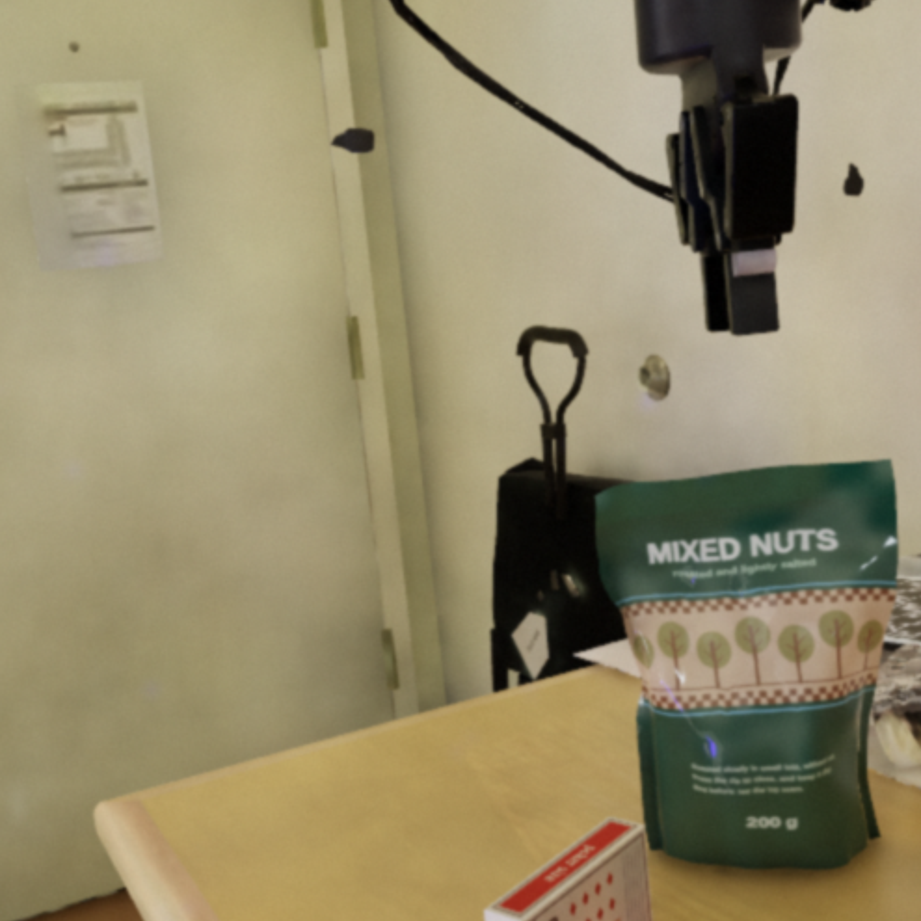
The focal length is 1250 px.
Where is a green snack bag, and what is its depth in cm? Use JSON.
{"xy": [730, 728], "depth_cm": 60.5}
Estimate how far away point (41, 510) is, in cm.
218.9
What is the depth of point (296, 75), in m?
2.330
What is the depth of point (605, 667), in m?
0.937
